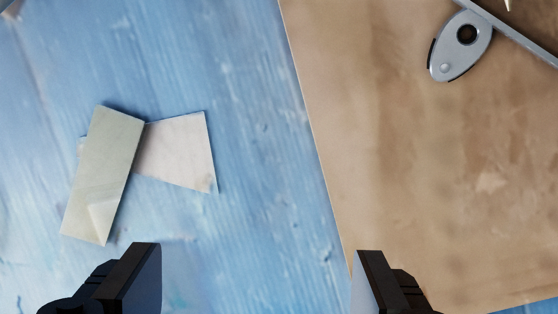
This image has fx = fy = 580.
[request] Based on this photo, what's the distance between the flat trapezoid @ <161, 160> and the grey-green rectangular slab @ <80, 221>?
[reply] 5.3 centimetres
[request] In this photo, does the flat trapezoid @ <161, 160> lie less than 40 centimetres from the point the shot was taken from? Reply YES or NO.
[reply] YES
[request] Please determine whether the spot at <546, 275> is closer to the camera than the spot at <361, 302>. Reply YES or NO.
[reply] NO
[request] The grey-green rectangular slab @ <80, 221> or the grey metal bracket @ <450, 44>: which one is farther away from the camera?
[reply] The grey-green rectangular slab
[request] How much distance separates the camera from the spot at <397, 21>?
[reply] 25.4 centimetres
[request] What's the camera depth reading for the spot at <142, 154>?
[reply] 29.0 centimetres
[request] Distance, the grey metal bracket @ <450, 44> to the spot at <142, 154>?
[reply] 15.5 centimetres
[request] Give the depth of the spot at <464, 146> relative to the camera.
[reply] 26.5 centimetres
